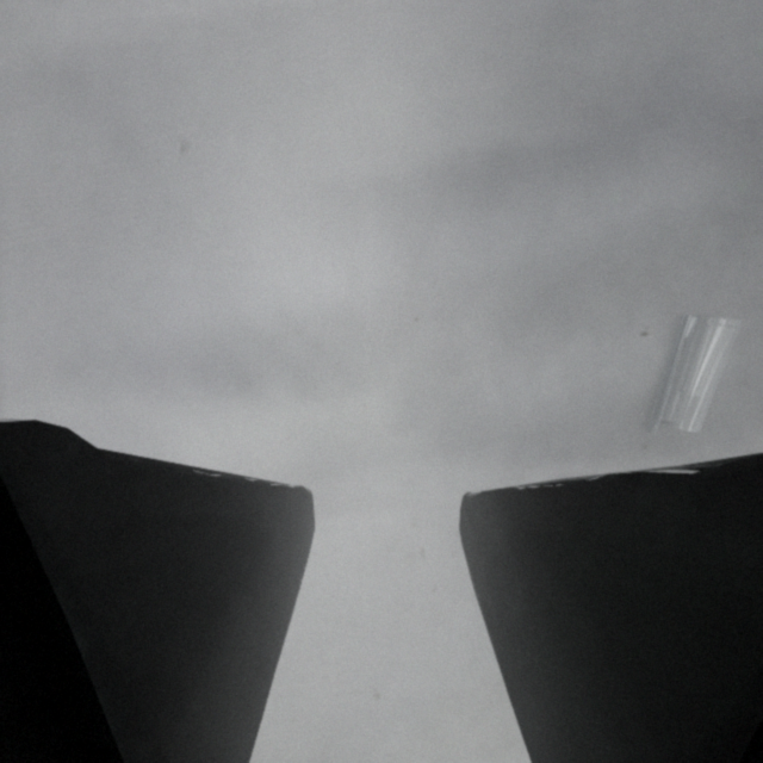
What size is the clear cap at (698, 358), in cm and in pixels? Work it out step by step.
Physical span ~ 3.9 cm
Edge pixels: (678, 429), (711, 317)
Apparent span = sqrt((711 - 678)**2 + (429 - 317)**2) = 117 px
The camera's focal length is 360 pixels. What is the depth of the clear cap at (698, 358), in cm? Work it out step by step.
Distance from the camera = focal length * physical span / apparent span = 360 * 3.9 / 117 = 12.0 cm
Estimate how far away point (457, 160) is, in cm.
11.4
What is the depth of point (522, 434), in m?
0.139
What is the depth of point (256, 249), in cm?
12.1
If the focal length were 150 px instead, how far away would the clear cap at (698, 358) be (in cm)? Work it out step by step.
Distance from the camera = focal length * physical span / apparent span = 150 * 3.9 / 117 = 5.0 cm
